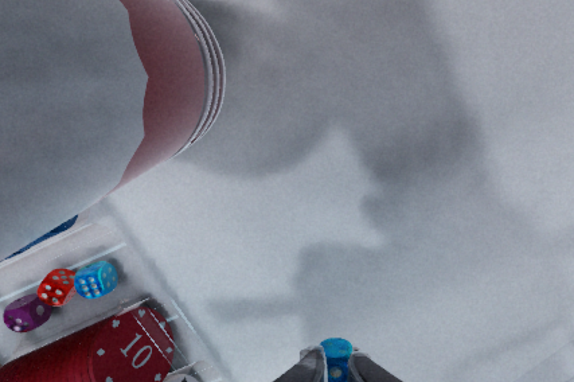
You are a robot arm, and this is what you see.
Q: lateral offset of the red die @ [51, 287] from the end effector's fingertips. Left by 12.2cm
Compute the left/right, up/down and forward/back components of the move to the purple die @ [30, 307], in the hand frame. Left by 13.4cm, up by 0.7cm and forward by 2.9cm
Compute the distance along the gripper's forward axis from the finger tips to the red die @ [51, 287]. 2.7cm
Going by the picture from the wrist, should the gripper shift up or shift down to point at the red die @ [51, 287]? Up
